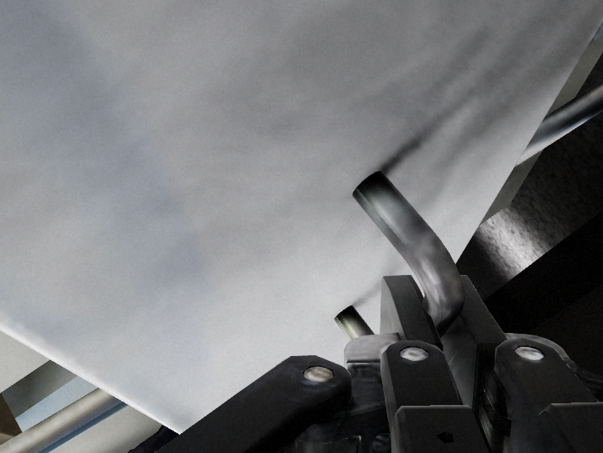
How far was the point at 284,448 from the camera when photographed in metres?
0.126

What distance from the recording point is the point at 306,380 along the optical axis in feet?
0.384

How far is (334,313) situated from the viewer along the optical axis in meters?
0.228

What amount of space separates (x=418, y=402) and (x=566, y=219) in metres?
1.230

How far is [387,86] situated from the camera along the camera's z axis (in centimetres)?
11.0

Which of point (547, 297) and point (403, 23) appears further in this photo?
point (547, 297)

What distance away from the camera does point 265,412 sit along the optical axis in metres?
0.108

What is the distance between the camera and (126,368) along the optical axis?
0.458ft

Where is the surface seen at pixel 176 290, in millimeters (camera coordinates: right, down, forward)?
(-22, 11, 123)

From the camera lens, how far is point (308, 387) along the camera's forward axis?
0.378 ft

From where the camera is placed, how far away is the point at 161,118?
0.078 meters

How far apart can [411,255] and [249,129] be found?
0.178 feet

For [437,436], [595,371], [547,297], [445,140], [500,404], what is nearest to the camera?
[437,436]

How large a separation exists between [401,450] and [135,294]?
49 mm

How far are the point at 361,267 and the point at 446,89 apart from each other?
81 millimetres

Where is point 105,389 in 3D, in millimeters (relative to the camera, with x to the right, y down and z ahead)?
(-41, 34, 143)

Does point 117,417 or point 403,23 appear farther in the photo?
point 117,417

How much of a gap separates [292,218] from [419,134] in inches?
1.25

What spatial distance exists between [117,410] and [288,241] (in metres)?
0.485

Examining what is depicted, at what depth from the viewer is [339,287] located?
0.666 ft

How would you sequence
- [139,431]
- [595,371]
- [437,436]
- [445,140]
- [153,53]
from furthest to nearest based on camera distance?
1. [139,431]
2. [595,371]
3. [445,140]
4. [437,436]
5. [153,53]

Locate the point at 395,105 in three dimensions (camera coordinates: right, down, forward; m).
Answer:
(0.016, -0.021, 0.119)

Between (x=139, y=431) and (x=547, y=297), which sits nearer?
(x=547, y=297)
